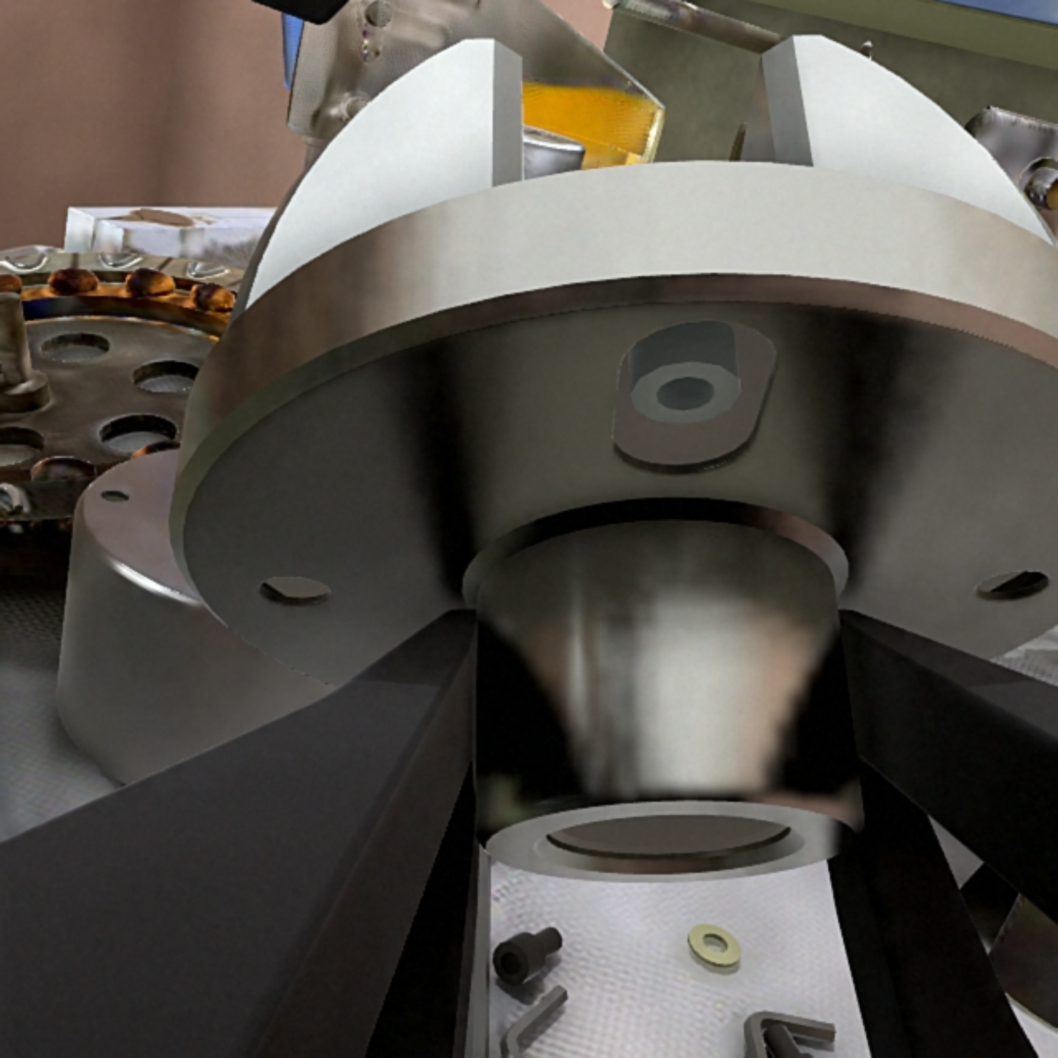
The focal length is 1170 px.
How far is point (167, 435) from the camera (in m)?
0.330
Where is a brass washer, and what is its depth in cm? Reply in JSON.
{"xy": [728, 938], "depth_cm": 22.4}
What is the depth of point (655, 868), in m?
0.100
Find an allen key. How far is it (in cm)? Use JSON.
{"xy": [518, 1030], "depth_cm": 19.0}
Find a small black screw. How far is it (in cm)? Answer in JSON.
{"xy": [513, 964], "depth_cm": 20.1}
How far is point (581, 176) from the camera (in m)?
0.070
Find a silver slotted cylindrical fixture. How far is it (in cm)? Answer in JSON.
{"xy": [665, 662], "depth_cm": 8.2}
